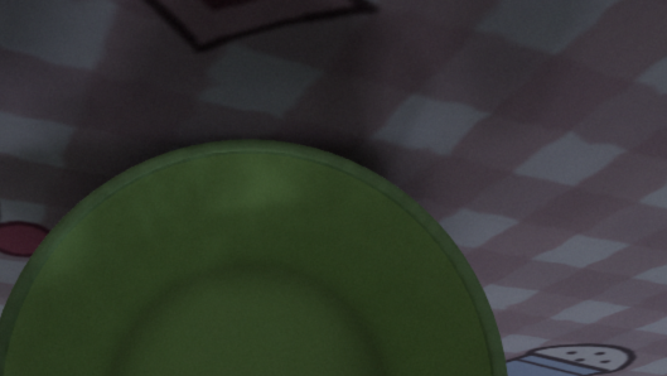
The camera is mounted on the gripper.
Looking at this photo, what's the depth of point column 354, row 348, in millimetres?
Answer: 138 millimetres
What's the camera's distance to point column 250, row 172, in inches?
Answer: 4 inches
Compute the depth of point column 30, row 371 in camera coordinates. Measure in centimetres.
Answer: 10 centimetres
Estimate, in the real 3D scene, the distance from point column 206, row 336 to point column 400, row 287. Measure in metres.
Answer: 0.04 metres
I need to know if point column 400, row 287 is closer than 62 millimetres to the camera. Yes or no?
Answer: no
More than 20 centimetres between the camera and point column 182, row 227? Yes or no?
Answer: no
